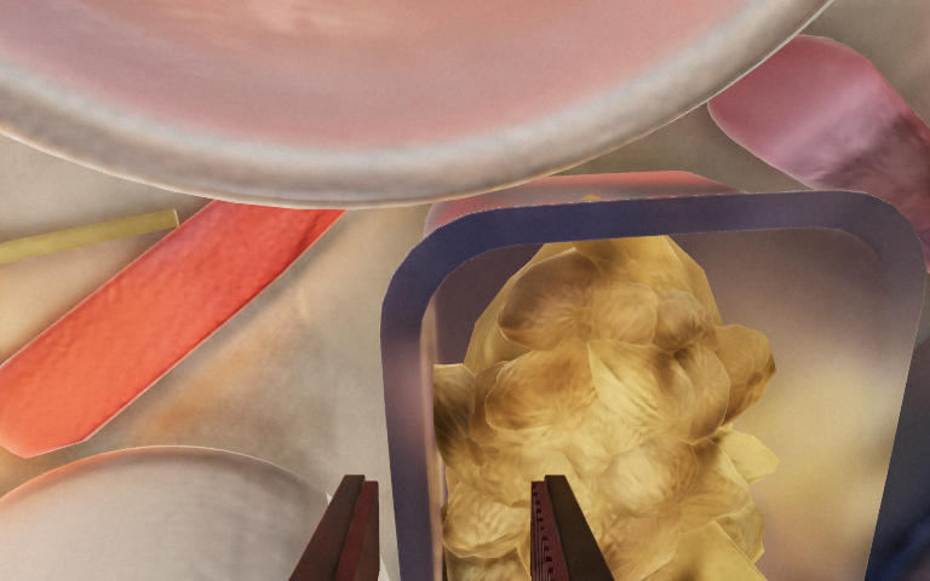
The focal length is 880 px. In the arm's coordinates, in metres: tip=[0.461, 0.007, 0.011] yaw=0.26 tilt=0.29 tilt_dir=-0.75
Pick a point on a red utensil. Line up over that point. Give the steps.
Red utensil: pixel (121, 363)
Going straight down, the gripper lands at: (435, 441)
Offset right in the image ≈ -0.085 m
Offset up in the image ≈ 0.002 m
Image right, in the arm's axes = (cos(yaw), sin(yaw)) = (cos(0.26), sin(0.26)) = (0.966, 0.257)
Image up, in the arm's axes = (-sin(yaw), cos(yaw)) = (-0.257, 0.966)
Move = offset right × image right + offset up × image up = -0.085 × (0.966, 0.257) + 0.002 × (-0.257, 0.966) = (-0.083, -0.020) m
Goal = tip + move = (0.461, 0.007) + (-0.083, -0.020) = (0.378, -0.013) m
Length of the move = √((-0.083)² + (-0.020)²) = 0.085 m
Lined up before moving (within 0.02 m)? 0.085 ≥ 0.02, so no
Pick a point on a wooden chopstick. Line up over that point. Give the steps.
Wooden chopstick: pixel (63, 241)
Going straight down, the gripper lands at: (435, 441)
Offset right in the image ≈ -0.095 m
Offset up in the image ≈ 0.040 m
Image right, in the arm's axes = (cos(yaw), sin(yaw)) = (cos(0.26), sin(0.26)) = (0.966, 0.257)
Image up, in the arm's axes = (-sin(yaw), cos(yaw)) = (-0.257, 0.966)
Move = offset right × image right + offset up × image up = -0.095 × (0.966, 0.257) + 0.040 × (-0.257, 0.966) = (-0.102, 0.014) m
Goal = tip + move = (0.461, 0.007) + (-0.102, 0.014) = (0.359, 0.021) m
Length of the move = √((-0.102)² + 0.014²) = 0.103 m
Lined up before moving (within 0.02 m)? 0.103 ≥ 0.02, so no
